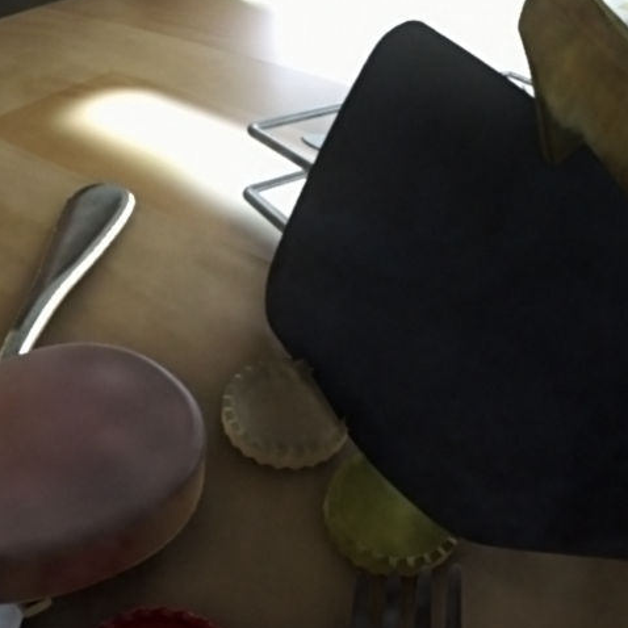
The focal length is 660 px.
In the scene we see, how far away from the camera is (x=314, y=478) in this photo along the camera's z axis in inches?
6.07

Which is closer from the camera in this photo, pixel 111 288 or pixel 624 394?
pixel 624 394

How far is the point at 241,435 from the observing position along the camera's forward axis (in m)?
0.152

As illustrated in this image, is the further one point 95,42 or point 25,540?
point 95,42

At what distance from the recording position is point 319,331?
0.564ft

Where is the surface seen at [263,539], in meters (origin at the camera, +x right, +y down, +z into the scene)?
(-0.010, 0.049, 0.140)

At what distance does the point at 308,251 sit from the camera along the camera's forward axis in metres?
0.179

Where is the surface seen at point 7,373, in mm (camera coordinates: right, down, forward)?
(-63, 13, 127)

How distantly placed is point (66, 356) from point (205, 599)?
0.196 ft

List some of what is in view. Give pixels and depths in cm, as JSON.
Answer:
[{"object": "cream disc", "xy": [292, 431], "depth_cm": 15.8}, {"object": "black spatula", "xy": [407, 260], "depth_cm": 14.9}]

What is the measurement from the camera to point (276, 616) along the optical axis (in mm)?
126

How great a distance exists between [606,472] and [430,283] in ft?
0.186

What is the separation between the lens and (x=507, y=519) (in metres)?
0.119

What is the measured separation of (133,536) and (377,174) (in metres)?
0.100

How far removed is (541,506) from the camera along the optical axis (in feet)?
0.371

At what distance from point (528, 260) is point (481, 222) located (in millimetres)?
15

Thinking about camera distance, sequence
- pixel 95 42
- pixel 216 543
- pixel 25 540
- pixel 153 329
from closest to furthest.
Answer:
pixel 25 540
pixel 216 543
pixel 153 329
pixel 95 42

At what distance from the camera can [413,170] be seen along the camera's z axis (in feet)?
0.489
